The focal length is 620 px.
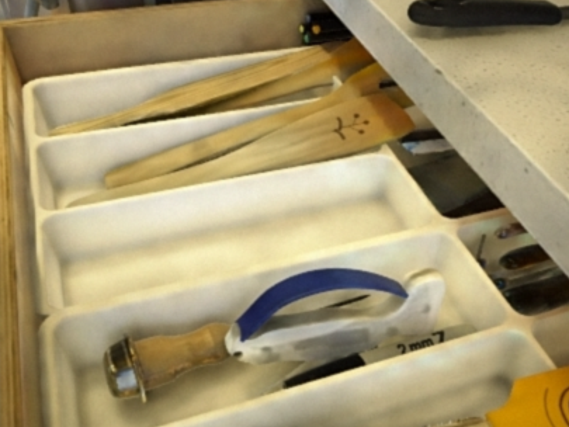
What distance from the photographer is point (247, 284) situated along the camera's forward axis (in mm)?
410

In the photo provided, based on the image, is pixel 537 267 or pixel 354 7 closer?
pixel 537 267

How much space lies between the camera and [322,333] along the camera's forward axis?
38.6cm

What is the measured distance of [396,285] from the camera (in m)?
0.389

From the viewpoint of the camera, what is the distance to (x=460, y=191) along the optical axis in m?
0.519

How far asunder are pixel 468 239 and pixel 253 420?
8.40 inches

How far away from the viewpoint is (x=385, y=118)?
1.737 ft

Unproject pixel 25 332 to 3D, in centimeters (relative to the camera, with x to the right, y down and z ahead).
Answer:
(-13.7, 6.3, 34.2)

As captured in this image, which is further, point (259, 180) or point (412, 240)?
point (259, 180)

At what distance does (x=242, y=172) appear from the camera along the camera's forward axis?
20.20 inches

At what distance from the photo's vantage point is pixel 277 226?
1.656 ft

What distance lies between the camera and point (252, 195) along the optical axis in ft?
1.614

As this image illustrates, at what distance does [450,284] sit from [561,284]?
76 millimetres

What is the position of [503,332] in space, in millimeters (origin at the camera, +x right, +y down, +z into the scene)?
(135, 73, 374)

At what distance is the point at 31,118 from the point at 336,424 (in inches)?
14.02

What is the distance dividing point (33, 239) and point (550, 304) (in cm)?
35.2

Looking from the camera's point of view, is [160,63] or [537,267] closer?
[537,267]
